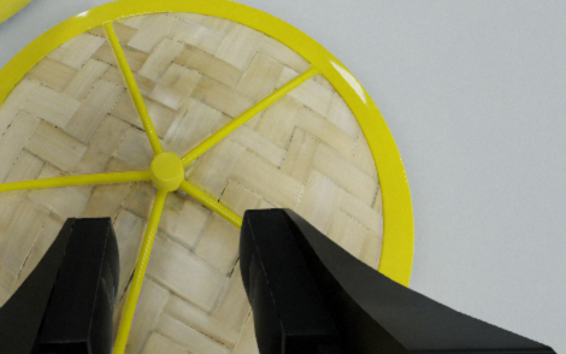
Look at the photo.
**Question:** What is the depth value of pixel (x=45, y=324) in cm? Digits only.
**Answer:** 7.4

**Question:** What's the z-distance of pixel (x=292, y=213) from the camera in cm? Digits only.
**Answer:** 11.2

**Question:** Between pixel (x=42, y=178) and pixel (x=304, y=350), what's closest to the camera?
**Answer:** pixel (x=304, y=350)

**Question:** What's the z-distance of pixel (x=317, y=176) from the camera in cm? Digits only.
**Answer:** 19.5

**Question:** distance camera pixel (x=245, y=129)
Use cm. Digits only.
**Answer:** 18.6

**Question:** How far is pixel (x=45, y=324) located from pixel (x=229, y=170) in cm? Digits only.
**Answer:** 11.0

